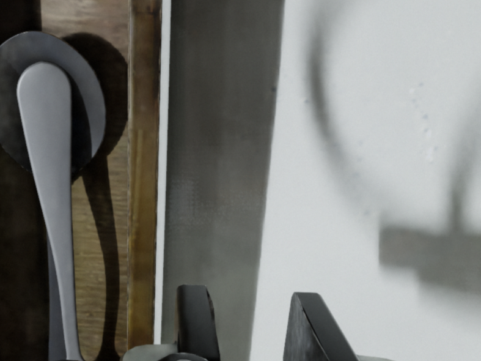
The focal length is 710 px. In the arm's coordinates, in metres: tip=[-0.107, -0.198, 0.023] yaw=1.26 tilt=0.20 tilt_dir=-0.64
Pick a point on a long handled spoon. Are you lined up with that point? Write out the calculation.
Long handled spoon: at (46, 148)
Spot straight below the gripper: (233, 168)
Gap right in the image ≈ -0.062 m
Gap up in the image ≈ 0.013 m
Image right, in the arm's axes = (cos(yaw), sin(yaw)) = (cos(1.26), sin(1.26)) = (0.306, 0.952)
Image up, in the arm's axes = (-sin(yaw), cos(yaw)) = (-0.952, 0.306)
Move = gap right * image right + gap up * image up = -0.062 * (0.306, 0.952) + 0.013 * (-0.952, 0.306) = (-0.031, -0.055) m
Goal = tip + move = (-0.107, -0.198) + (-0.031, -0.055) = (-0.138, -0.253) m
Length of the move = sqrt((-0.031)^2 + (-0.055)^2) = 0.063 m
Lined up (within 0.02 m)? 0.063 >= 0.02, so no
